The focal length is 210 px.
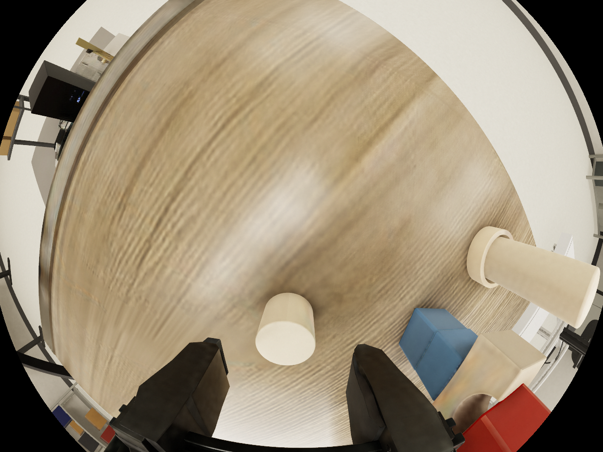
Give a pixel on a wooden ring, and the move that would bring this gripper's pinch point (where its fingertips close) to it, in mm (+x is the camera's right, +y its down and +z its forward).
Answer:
[482, 239], offset (121, -47, 32)

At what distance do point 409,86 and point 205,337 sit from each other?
0.208 metres

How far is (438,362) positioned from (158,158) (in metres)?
0.192

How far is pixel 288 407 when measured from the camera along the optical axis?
0.439 feet

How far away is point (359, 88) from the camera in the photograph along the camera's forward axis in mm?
100

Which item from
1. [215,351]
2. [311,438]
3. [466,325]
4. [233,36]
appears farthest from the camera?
[311,438]

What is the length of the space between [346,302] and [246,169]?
9.3 centimetres

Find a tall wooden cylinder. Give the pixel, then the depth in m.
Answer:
(522,270), 0.067 m

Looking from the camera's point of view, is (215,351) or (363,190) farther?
(363,190)

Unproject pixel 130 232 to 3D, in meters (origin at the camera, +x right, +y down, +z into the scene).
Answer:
(-0.115, 0.005, 0.112)

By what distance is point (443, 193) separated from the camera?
0.108 meters

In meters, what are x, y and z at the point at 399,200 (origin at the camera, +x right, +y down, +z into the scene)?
(0.054, -0.014, 0.109)

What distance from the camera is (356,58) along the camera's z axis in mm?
97

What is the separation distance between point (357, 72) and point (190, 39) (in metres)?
0.114

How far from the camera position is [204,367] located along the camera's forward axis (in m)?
0.054

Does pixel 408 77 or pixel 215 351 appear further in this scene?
pixel 408 77

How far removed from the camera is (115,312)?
0.403 feet

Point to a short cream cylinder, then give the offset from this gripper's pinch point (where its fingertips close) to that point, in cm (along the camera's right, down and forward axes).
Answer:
(292,326), offset (0.2, -1.1, 1.6)

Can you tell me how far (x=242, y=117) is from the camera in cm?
10.3

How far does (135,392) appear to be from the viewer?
14.1 centimetres
